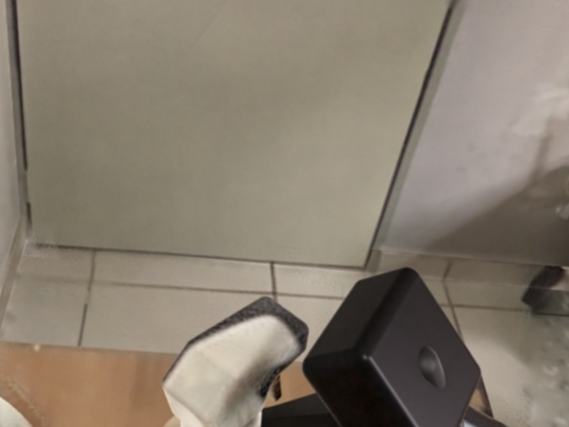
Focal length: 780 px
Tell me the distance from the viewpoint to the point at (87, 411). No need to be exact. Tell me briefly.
52 centimetres.

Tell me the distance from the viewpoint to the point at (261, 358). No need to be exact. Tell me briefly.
25 centimetres.

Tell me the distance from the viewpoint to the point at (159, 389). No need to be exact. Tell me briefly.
55 centimetres.

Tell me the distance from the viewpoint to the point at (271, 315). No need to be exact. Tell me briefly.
26 centimetres.

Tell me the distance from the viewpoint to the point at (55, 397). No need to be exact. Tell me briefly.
53 centimetres.

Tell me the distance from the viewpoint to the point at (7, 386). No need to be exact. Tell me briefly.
53 centimetres.

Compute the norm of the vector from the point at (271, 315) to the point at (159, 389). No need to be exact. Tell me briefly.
It comes to 31 centimetres.

